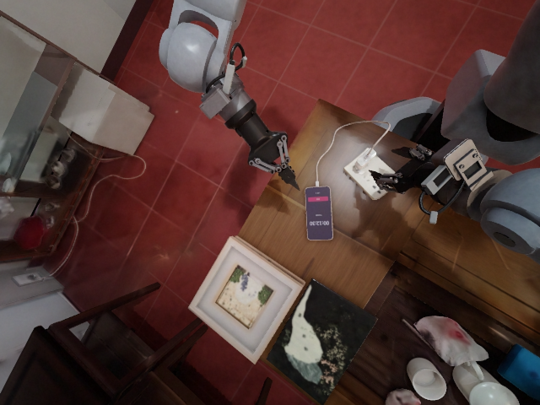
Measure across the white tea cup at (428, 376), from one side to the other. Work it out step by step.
True span ≈ 7.9 cm
Opposite edges: (414, 387), (437, 370)
Span in pixels = √((437 − 414)² + (387 − 370)²) = 29 px
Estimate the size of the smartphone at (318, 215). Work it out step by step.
True span ≈ 16.0 cm
Opposite edges: (317, 186), (320, 240)
Span in pixels = √((320 − 317)² + (240 − 186)²) = 54 px
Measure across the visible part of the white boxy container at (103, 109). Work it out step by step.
True span ≈ 38.6 cm
Opposite edges: (87, 140), (116, 86)
Span in pixels = √((116 − 87)² + (140 − 86)²) = 61 px
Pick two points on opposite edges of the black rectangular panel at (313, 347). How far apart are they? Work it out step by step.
True span ≈ 29.0 cm
Opposite edges: (293, 381), (345, 297)
Span in pixels = √((345 − 293)² + (381 − 297)²) = 99 px
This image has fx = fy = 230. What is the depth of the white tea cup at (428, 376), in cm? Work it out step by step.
Depth = focal length × true span / span in pixels = 230 × 7.9 / 29 = 62.7 cm
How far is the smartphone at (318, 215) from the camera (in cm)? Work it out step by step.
Depth = focal length × true span / span in pixels = 230 × 16.0 / 54 = 68.1 cm
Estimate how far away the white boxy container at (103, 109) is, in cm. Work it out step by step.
Depth = focal length × true span / span in pixels = 230 × 38.6 / 61 = 145.5 cm
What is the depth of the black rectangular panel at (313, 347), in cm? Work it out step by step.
Depth = focal length × true span / span in pixels = 230 × 29.0 / 99 = 67.4 cm
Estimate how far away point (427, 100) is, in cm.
100.4
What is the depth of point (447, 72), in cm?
124.7
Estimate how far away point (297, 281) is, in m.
0.66
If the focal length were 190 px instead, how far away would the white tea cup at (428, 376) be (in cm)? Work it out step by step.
Depth = focal length × true span / span in pixels = 190 × 7.9 / 29 = 51.8 cm
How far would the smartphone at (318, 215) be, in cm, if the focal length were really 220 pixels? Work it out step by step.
Depth = focal length × true span / span in pixels = 220 × 16.0 / 54 = 65.2 cm
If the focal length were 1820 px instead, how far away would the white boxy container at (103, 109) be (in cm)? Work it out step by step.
Depth = focal length × true span / span in pixels = 1820 × 38.6 / 61 = 1151.7 cm
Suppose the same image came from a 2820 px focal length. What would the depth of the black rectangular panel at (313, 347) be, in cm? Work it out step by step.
Depth = focal length × true span / span in pixels = 2820 × 29.0 / 99 = 826.1 cm
